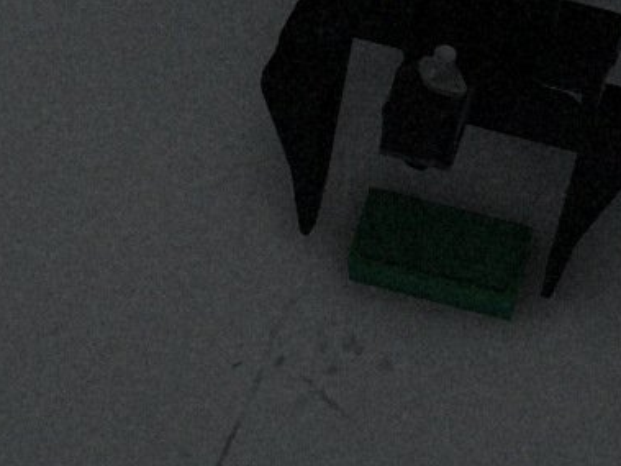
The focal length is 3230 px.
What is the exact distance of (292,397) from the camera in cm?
120.4

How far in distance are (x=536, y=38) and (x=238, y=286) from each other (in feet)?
0.530

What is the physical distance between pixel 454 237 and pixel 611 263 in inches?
2.51

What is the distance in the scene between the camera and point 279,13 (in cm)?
127.0

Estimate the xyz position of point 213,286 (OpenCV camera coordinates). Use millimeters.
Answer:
(-37, 20, 1224)

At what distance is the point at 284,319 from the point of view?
1.217 meters

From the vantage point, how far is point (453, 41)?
1.127 m

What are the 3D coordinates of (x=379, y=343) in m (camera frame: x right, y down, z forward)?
(0.026, 0.042, 1.211)

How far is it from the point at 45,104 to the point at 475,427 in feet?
0.704

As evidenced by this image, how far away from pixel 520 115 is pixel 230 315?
151mm

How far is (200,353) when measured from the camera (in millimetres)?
1213

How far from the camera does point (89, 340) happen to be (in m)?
1.217

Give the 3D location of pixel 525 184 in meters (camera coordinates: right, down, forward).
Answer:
(0.082, -0.018, 1.235)

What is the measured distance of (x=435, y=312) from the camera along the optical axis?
121.5 centimetres

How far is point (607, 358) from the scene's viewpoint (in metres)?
1.204

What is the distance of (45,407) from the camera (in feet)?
3.960
